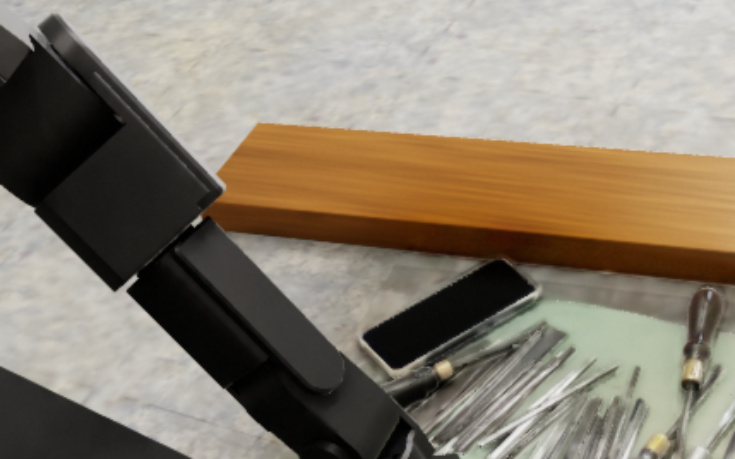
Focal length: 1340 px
Distance of the brown wooden plank seen at (561,223) relative to the black handled chisel seen at (412,386)? Reply in plain English. The vector from the black handled chisel seen at (412,386) to the brown wooden plank seen at (561,223) has a length of 0.25 m.
Estimate the camera's range to the black handled chisel seen at (412,386). Reply in plain English. The camera depth at the black handled chisel seen at (412,386) is 1.26 m.
At what distance from the camera does the brown wooden plank seen at (561,223) appear? Reply in plain English. In this image, the depth of the brown wooden plank seen at (561,223) is roughly 1.38 m.
distance camera the spot at (670,16)
Reply in plain English. The camera sees the spot at (670,16) at a depth of 1.76 m.
Could you estimate how far the spot at (581,65) is from the camera? Reply in plain English. Looking through the camera, the spot at (581,65) is about 1.71 m away.
